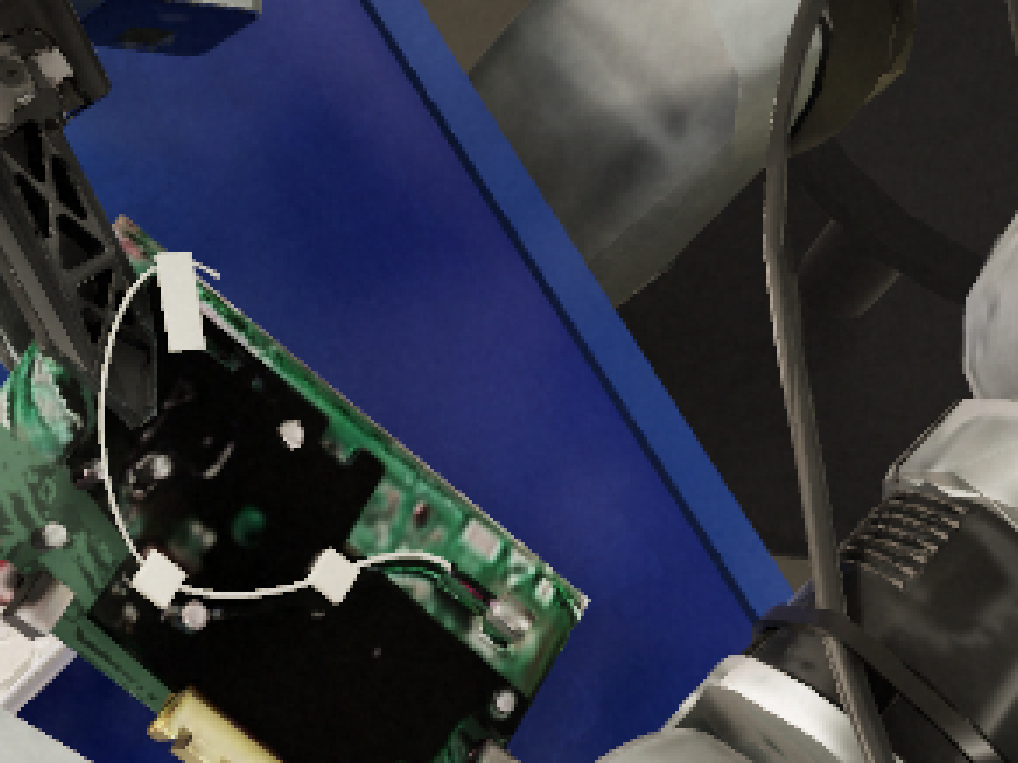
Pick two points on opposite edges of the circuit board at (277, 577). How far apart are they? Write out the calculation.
Real span ≈ 16.4 cm
Opposite edges: (11, 371), (517, 762)
Apparent span = sqrt((517 - 11)^2 + (762 - 371)^2) = 639 px
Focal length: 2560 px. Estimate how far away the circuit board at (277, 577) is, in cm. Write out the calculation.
Distance = focal length * real span / apparent span = 2560 * 16.4 / 639 = 65.7 cm
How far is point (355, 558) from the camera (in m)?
0.645
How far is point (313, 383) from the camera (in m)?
0.649
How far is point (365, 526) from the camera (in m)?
0.652
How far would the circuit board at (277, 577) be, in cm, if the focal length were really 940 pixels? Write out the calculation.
Distance = focal length * real span / apparent span = 940 * 16.4 / 639 = 24.1 cm
